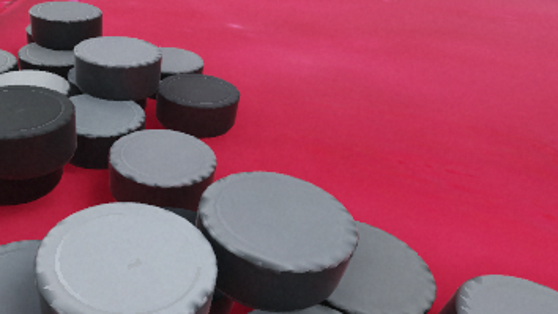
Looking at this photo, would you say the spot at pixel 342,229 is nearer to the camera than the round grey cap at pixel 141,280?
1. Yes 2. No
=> 2
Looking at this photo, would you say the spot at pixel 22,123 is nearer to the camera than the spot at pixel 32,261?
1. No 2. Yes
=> 1
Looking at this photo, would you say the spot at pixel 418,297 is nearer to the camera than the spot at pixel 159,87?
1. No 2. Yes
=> 2
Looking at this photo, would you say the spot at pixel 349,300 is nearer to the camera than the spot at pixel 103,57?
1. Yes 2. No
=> 1
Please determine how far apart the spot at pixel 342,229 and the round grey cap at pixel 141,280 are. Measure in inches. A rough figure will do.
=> 2 inches
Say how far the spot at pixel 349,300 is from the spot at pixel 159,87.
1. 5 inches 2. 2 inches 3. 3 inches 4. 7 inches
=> 1
